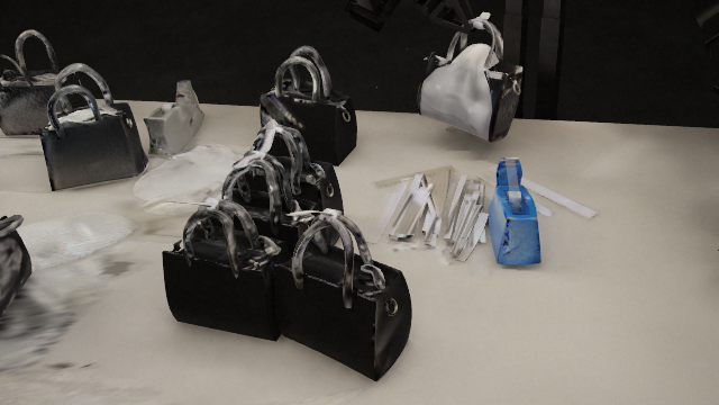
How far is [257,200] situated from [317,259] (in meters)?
0.21

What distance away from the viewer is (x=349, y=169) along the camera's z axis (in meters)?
1.65

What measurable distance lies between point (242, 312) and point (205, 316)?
76mm

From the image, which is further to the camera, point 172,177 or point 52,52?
point 52,52

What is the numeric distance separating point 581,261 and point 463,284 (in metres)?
0.22

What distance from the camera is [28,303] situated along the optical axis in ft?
4.39

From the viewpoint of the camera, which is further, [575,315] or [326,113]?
[326,113]

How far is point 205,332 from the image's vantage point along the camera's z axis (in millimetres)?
1247

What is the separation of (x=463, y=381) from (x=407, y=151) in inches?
27.39

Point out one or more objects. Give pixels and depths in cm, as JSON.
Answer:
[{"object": "stuffed handbag", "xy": [88, 131], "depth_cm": 159.9}, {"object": "black handbag", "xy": [357, 330], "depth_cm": 109.6}, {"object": "flat white sheet", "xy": [189, 171], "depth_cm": 166.7}]

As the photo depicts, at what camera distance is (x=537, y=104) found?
1998 millimetres

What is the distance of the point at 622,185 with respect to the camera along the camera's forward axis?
1.53 metres

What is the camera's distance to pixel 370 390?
1119 millimetres

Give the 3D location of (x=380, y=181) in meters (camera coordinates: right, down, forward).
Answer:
(0.044, -0.044, 1.600)

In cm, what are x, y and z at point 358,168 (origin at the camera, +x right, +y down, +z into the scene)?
(-0.1, -7.5, 165.5)

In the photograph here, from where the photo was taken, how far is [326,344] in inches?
45.35

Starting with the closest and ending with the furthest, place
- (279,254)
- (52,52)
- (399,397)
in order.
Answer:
(399,397)
(279,254)
(52,52)

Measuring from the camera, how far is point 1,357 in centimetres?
122.9
